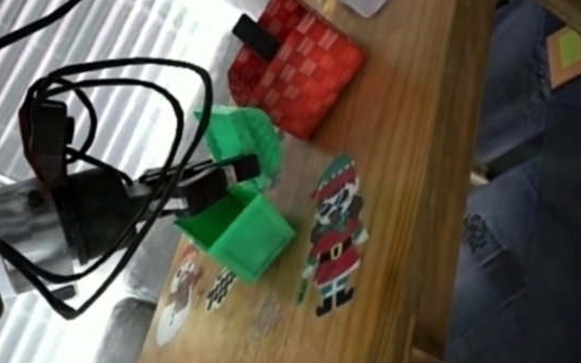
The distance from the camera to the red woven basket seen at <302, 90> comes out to 0.633 metres.
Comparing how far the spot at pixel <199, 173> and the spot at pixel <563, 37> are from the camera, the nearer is the spot at pixel <199, 173>.
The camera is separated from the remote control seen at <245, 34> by 0.709 metres.
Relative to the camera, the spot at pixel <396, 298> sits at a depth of 0.433 metres.
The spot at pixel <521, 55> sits 1.272 metres from the camera.
